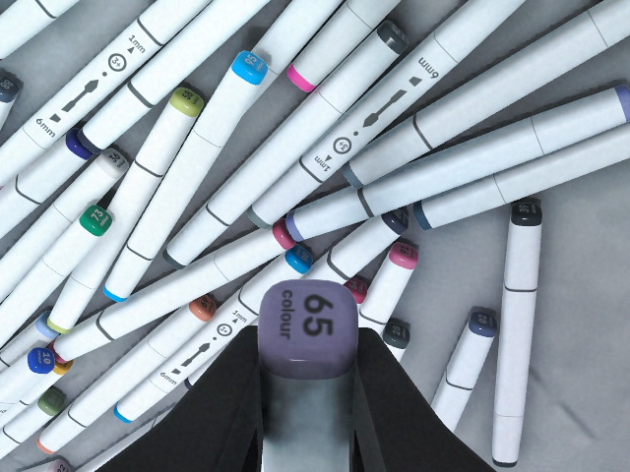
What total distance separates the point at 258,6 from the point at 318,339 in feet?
0.74

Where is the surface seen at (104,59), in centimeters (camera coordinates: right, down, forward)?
(-8.5, -7.2, 31.9)

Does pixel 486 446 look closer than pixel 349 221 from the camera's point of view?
No

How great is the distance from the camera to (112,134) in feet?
1.10

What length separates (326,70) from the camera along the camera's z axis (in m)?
0.31

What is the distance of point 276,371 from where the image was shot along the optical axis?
99 mm

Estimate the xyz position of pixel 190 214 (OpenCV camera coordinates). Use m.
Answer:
(-0.059, -0.010, 0.369)

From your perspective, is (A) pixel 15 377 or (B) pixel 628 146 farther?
(A) pixel 15 377

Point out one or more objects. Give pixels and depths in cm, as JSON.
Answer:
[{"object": "white marker", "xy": [220, 106], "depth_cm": 30.4}]

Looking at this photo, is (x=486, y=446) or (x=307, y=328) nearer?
(x=307, y=328)

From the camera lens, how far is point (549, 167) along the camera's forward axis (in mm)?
314

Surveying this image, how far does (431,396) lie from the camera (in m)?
0.41

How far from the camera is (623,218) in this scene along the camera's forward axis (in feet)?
1.11

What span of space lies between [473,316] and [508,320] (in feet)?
0.06

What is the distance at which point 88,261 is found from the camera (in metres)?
0.37

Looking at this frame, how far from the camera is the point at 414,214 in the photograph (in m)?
0.34

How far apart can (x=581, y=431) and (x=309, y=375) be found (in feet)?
1.14

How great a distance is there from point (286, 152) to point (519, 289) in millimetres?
120
